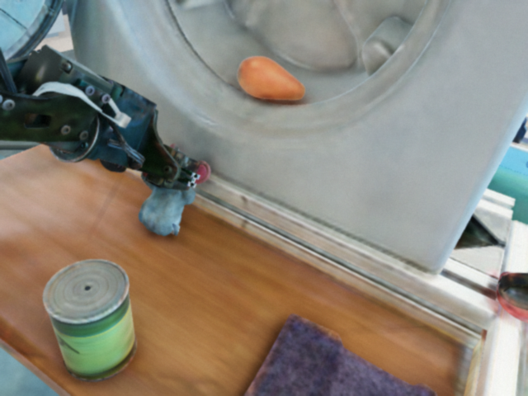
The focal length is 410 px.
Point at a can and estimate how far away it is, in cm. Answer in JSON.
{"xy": [68, 299], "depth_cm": 21.2}
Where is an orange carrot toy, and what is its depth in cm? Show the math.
Position in the image: (261, 78)
Endpoints: (239, 66), (301, 97)
Size in pixels = √((301 − 239)² + (97 − 66)²) = 69 px
Actual size ≈ 5.5 cm
Distance = focal length × actual size ÷ size in pixels = 410 × 5.5 ÷ 69 = 32.7 cm
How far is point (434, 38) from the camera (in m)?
0.214
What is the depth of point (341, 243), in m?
0.301
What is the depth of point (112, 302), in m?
0.214
